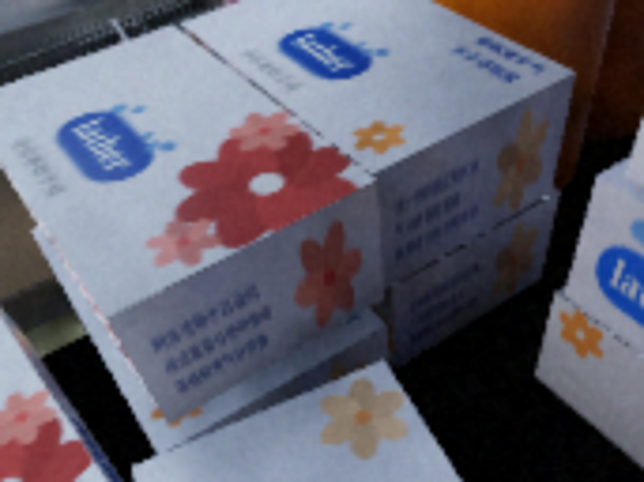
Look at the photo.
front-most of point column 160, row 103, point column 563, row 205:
Point column 160, row 103.
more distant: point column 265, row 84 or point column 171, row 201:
Point column 265, row 84.
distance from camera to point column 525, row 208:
17.1 centimeters.
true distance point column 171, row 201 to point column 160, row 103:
4.0 centimeters.
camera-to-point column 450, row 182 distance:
14.8 centimeters.
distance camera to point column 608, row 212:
12.4 centimeters.
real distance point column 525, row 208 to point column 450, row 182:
3.6 centimeters.
